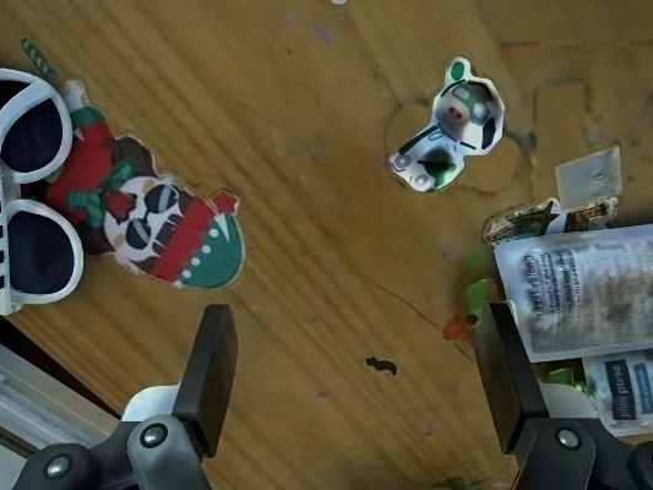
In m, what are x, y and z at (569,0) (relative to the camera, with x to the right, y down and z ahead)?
(0.107, -0.108, 0.202)

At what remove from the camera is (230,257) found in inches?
10.31

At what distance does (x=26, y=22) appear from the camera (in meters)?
0.22

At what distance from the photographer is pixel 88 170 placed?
0.25m

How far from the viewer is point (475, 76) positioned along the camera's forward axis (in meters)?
0.22

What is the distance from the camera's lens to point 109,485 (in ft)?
0.33

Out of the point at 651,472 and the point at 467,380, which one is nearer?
the point at 651,472

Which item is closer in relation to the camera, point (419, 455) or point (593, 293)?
point (593, 293)

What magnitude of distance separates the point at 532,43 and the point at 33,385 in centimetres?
70.6

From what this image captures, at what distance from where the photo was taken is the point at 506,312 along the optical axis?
0.430ft

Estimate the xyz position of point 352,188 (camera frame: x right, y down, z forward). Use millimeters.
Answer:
(14, -30, 242)

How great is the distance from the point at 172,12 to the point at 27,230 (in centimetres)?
13.6

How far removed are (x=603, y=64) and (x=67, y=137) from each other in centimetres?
25.9

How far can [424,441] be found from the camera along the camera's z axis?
31.0cm

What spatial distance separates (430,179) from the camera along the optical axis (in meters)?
0.24

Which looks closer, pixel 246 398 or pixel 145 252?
pixel 145 252

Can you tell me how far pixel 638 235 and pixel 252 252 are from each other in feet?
0.67
